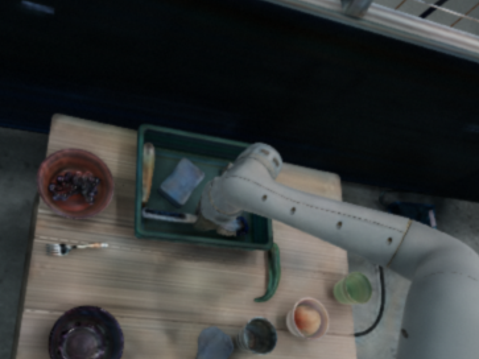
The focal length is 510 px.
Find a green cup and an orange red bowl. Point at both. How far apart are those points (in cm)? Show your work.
Green cup: at (351, 291), depth ≈ 130.2 cm
Orange red bowl: at (61, 160), depth ≈ 110.6 cm
Gap in the image plane ≈ 74.9 cm
Depth gap = 130.2 - 110.6 = 19.6 cm
Straight-line distance = sqrt(gap in the image plane^2 + depth gap^2) = sqrt(74.9^2 + 19.6^2) = 77.4 cm
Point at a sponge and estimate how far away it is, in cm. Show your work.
Position in the image: (178, 178)
Opposite edges: (170, 174), (192, 192)
Apparent span = sqrt((192 - 170)^2 + (192 - 174)^2) = 28 px
True span ≈ 6.7 cm
Depth = focal length * true span / apparent span = 510 * 6.7 / 28 = 122.0 cm
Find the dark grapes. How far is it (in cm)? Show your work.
Position in the image: (67, 188)
Opposite edges: (49, 183), (97, 189)
Apparent span = sqrt((97 - 49)^2 + (189 - 183)^2) = 48 px
True span ≈ 10.0 cm
Depth = focal length * true span / apparent span = 510 * 10.0 / 48 = 106.2 cm
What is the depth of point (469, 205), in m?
2.268
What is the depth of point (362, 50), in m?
1.296
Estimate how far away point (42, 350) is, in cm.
99.2
